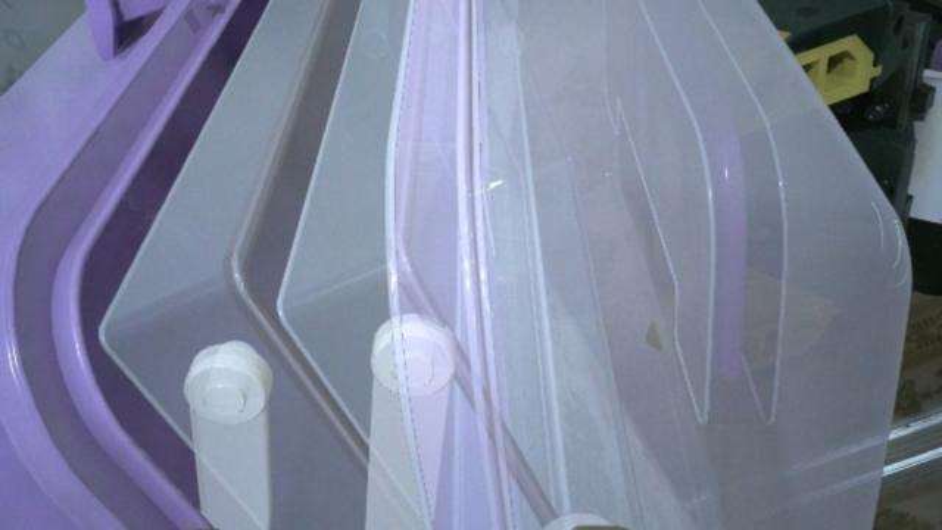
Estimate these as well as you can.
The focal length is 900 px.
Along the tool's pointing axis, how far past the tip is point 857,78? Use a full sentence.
Depth-wise, along the approach, point 857,78 lies in front of the fingers by 173 millimeters.
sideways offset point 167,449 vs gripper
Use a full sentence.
The lateral move that lines the hand up with point 167,449 is 65 millimeters left.
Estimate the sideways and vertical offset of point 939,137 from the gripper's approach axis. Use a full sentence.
The in-plane displacement from the gripper axis to point 939,137 amounts to 168 millimeters right and 27 millimeters down.
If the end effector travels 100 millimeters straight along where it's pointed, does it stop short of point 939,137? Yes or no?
yes
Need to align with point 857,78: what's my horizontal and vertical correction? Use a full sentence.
The sideways and vertical offset from the gripper's axis to point 857,78 is 122 millimeters right and 1 millimeter up.
